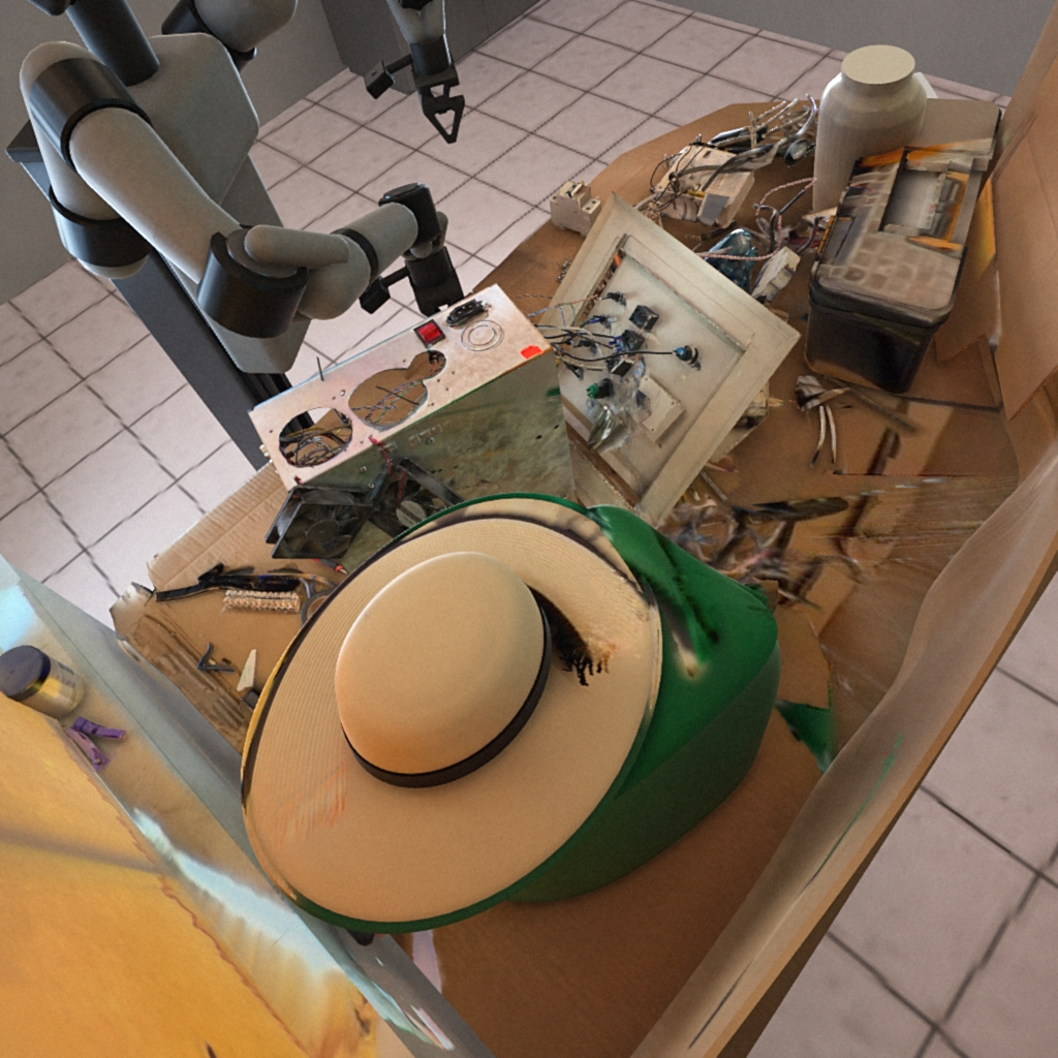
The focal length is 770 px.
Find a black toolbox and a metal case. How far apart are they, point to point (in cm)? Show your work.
Black toolbox: at (885, 261), depth ≈ 98.1 cm
Metal case: at (510, 405), depth ≈ 82.3 cm
Difference across the image ≈ 51.9 cm
Depth difference = 98.1 - 82.3 = 15.8 cm
Distance = sqrt(difference across the image^2 + depth difference^2) = sqrt(51.9^2 + 15.8^2) = 54.3 cm
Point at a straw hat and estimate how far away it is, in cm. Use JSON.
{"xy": [444, 644], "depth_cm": 49.9}
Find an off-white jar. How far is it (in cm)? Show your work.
Pixel: (871, 119)
Edge pixels: (818, 125), (917, 134)
Apparent size = sqrt((917 - 818)^2 + (134 - 125)^2) = 99 px
True size ≈ 13.6 cm
Distance from the camera = focal length * true size / apparent size = 770 * 13.6 / 99 = 105.8 cm
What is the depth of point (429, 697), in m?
0.48
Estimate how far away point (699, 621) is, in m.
0.59
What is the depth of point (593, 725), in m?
0.55
